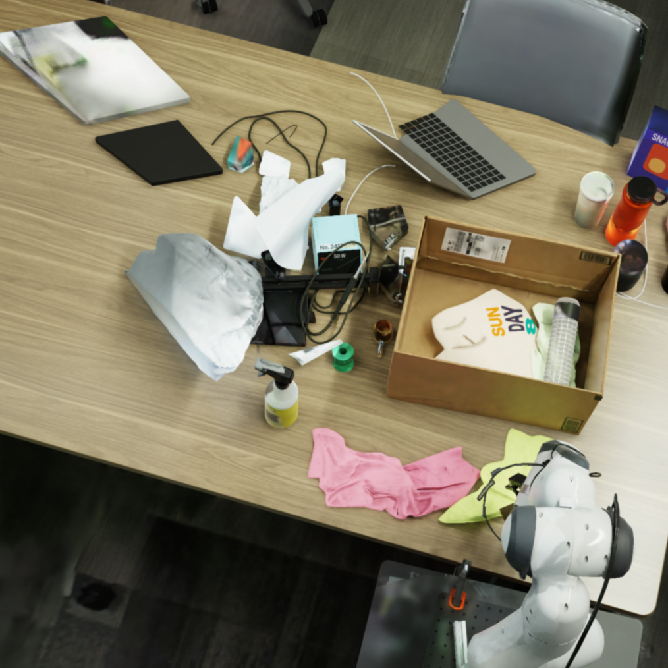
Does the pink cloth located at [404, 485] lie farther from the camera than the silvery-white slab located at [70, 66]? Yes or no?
No.

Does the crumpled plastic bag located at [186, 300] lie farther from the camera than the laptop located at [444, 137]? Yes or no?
No.

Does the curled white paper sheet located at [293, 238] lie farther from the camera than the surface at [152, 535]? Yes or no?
No.

